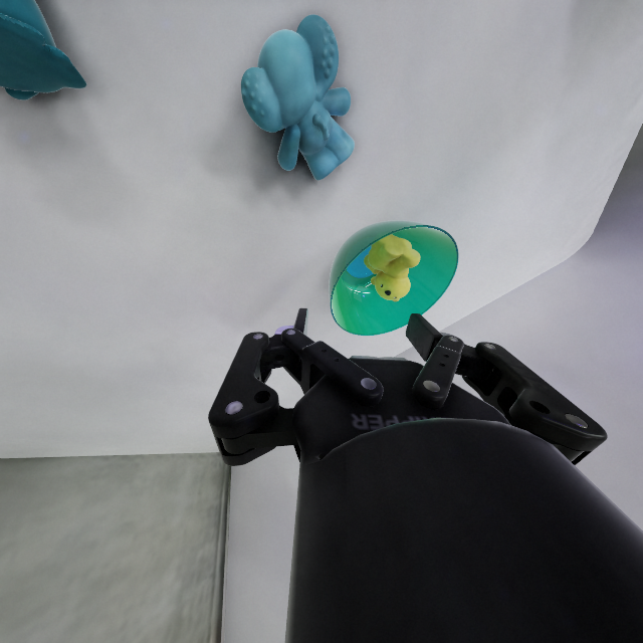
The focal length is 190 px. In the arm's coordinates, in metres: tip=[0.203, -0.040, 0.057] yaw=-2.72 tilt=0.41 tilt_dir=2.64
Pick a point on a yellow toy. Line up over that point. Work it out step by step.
Yellow toy: at (393, 269)
Spot straight below the gripper: (333, 270)
Offset right in the image ≈ 0.079 m
Offset up in the image ≈ -0.006 m
Image right, in the arm's axes = (cos(yaw), sin(yaw)) = (cos(-2.72), sin(-2.72)) = (-0.912, -0.409)
Image up, in the arm's axes = (-sin(yaw), cos(yaw)) = (0.409, -0.912)
Move = offset right × image right + offset up × image up = 0.079 × (-0.912, -0.409) + (-0.006) × (0.409, -0.912) = (-0.075, -0.027) m
Goal = tip + move = (0.203, -0.040) + (-0.075, -0.027) = (0.128, -0.067) m
Distance to move = √((-0.075)² + (-0.027)²) = 0.080 m
Lined up before moving (within 0.02 m)? 0.080 ≥ 0.02, so no
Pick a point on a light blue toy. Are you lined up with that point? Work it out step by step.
Light blue toy: at (286, 58)
Spot straight below the gripper: (333, 270)
Offset right in the image ≈ -0.039 m
Offset up in the image ≈ 0.145 m
Image right, in the arm's axes = (cos(yaw), sin(yaw)) = (cos(-2.72), sin(-2.72)) = (-0.912, -0.409)
Image up, in the arm's axes = (-sin(yaw), cos(yaw)) = (0.409, -0.912)
Move = offset right × image right + offset up × image up = -0.039 × (-0.912, -0.409) + 0.145 × (0.409, -0.912) = (0.095, -0.116) m
Goal = tip + move = (0.203, -0.040) + (0.095, -0.116) = (0.298, -0.156) m
Distance to move = √(0.095² + (-0.116)²) = 0.150 m
Lined up (within 0.02 m)? 0.150 ≥ 0.02, so no
